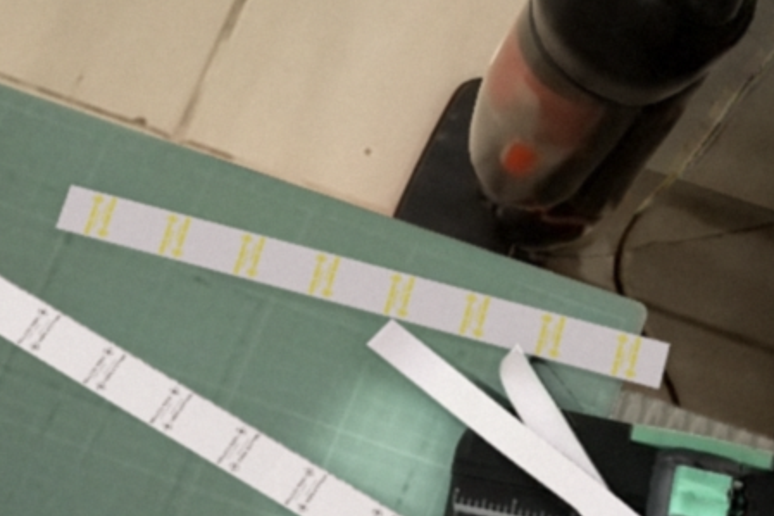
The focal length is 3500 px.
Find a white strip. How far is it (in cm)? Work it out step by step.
Pixel: (419, 309)
Opposite edges: (63, 206), (663, 366)
Size in the image = sqrt((663 - 63)^2 + (366 - 206)^2) = 621 px
Actual size ≈ 27.9 cm
Depth = focal length * actual size / size in the image = 3500 * 27.9 / 621 = 157.2 cm
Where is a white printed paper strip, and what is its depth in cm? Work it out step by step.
Pixel: (185, 411)
Opposite edges: (172, 438), (198, 395)
Size in the image = sqrt((198 - 172)^2 + (438 - 395)^2) = 50 px
Actual size ≈ 2.3 cm
Depth = focal length * actual size / size in the image = 3500 * 2.3 / 50 = 161.0 cm
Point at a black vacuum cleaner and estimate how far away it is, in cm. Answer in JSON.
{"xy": [547, 137], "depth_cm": 230.8}
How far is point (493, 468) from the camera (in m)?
1.52
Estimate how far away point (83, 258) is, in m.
1.58
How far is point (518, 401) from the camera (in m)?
1.53
